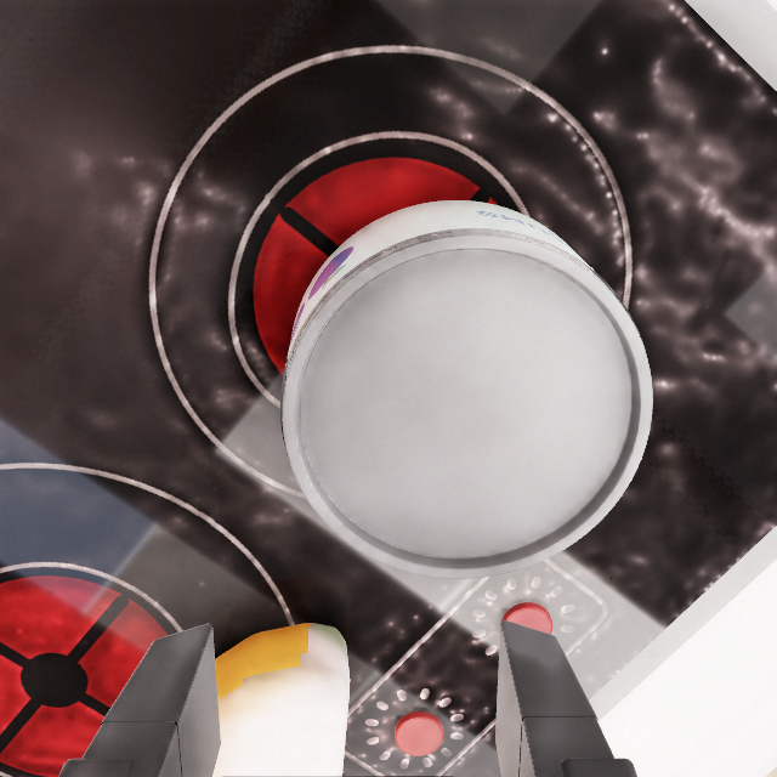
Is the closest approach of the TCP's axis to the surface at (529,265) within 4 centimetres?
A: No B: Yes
A: No
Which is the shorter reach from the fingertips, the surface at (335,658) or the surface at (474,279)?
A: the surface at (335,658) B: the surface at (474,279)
A: the surface at (335,658)
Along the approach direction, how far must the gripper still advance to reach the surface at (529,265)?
0.7 centimetres
